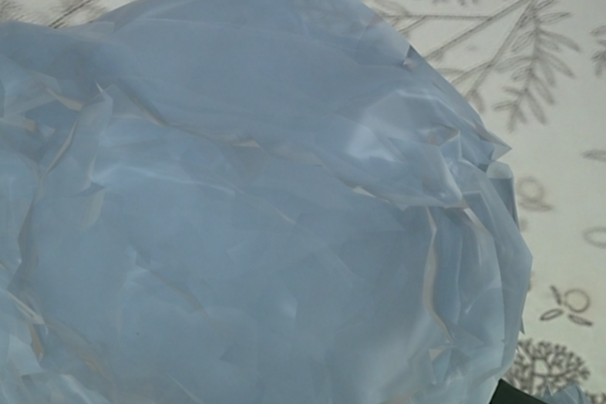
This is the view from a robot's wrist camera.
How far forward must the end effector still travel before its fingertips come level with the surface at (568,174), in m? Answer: 0.052 metres in the pointing direction.
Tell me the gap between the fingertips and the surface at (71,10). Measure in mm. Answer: Distance is 102 millimetres.
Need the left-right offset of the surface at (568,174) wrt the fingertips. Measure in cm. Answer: From here, 8.7 centimetres right.
